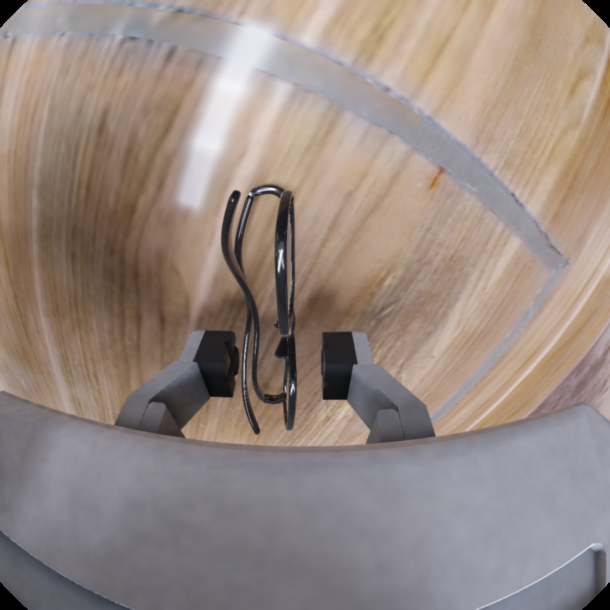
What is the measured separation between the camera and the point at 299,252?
0.14 metres

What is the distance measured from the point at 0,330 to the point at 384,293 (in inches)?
11.24

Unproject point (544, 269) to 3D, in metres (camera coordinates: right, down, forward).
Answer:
(0.189, -0.028, 0.167)

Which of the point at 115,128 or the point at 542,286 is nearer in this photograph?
the point at 115,128

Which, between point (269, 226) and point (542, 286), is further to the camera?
point (542, 286)

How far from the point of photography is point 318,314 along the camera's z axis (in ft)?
0.52

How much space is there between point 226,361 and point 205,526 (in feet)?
0.17

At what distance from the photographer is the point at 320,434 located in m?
0.24

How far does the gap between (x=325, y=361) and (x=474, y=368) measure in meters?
0.21

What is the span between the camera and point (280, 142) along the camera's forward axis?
105 mm

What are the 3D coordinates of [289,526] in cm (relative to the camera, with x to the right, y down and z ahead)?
(-0.3, 3.7, 3.7)

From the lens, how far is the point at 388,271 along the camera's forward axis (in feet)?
0.49

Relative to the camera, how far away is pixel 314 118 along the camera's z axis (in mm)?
100

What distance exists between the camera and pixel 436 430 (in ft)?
0.93

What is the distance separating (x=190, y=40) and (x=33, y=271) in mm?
149

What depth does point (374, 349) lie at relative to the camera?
18.3 cm

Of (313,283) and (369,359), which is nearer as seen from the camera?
(369,359)

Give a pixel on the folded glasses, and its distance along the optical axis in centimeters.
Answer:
(286,226), 8.9 centimeters
